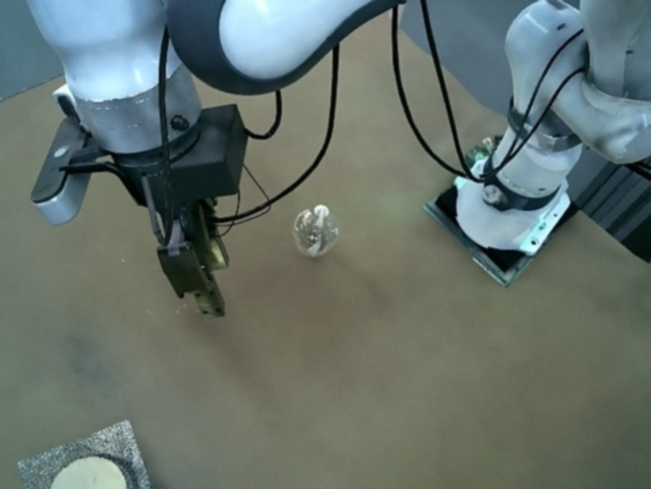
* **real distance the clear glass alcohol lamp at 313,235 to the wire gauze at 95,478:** 46.2 cm
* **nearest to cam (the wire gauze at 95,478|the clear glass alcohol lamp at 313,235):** the wire gauze
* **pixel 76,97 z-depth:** 47.7 cm
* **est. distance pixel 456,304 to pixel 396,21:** 67.6 cm
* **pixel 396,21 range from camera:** 47.8 cm
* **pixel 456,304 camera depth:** 108.3 cm
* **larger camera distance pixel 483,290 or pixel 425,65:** pixel 425,65
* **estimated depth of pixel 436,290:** 108.9 cm
